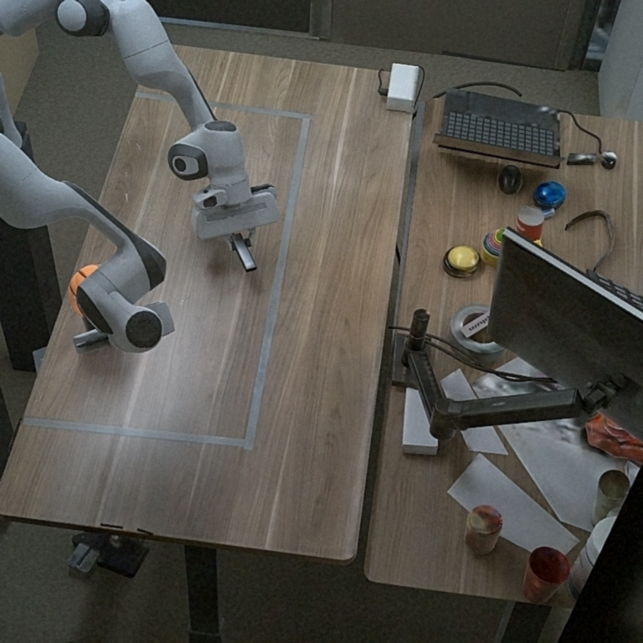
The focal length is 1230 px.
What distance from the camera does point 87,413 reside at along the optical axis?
2628 millimetres

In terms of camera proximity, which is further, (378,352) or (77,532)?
(77,532)

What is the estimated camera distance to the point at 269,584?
3.346 meters

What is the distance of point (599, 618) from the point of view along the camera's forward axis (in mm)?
2438

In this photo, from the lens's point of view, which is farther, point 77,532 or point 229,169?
point 77,532

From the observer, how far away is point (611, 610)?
240.8 centimetres

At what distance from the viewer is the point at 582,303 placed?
2352mm

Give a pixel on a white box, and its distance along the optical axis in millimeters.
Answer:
[403,96], 3224 millimeters

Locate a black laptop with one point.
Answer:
[467, 117]

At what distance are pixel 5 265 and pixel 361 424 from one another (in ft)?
4.099

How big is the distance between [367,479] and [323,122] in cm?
104.4

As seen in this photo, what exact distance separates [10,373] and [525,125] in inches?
66.97

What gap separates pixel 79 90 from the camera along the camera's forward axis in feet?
14.915

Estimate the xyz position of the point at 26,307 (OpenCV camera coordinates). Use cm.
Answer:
(-83.8, -3.9, 349.7)

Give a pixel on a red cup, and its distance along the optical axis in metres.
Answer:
[547, 572], 2.461 metres

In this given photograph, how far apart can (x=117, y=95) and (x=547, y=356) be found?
2504mm

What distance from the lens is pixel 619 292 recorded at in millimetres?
2940

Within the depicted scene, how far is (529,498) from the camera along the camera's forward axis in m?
2.603

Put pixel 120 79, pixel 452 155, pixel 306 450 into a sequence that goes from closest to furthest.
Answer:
pixel 306 450, pixel 452 155, pixel 120 79

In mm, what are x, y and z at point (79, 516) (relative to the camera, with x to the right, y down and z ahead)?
(-485, 393, 2473)

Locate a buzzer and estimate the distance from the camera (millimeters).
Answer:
[462, 266], 2960 millimeters
